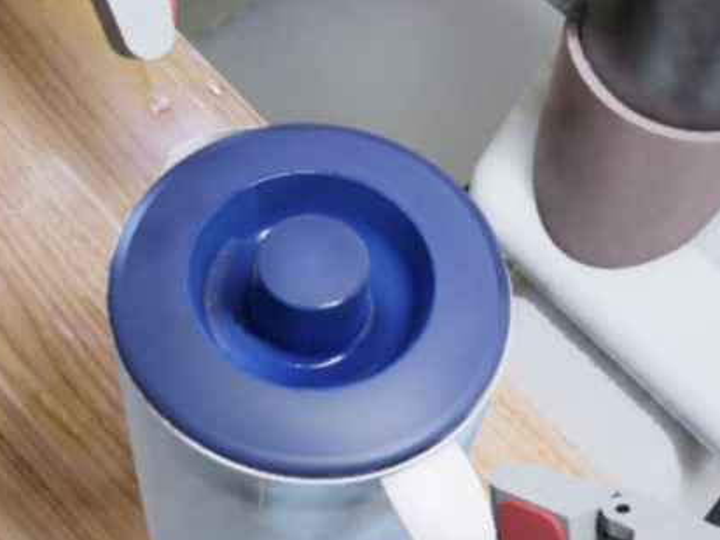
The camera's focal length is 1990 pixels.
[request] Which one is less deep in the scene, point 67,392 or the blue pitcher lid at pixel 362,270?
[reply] the blue pitcher lid at pixel 362,270
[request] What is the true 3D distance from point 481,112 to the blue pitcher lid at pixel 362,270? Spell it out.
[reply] one thousand four hundred seventy-five millimetres
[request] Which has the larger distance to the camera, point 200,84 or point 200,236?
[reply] point 200,84
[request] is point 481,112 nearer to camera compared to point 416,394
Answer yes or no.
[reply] no
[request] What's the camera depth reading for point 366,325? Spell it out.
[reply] seven hundred ninety-five millimetres
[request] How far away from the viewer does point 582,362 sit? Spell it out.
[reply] one thousand four hundred millimetres
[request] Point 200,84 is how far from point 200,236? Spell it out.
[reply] three hundred eighty-one millimetres
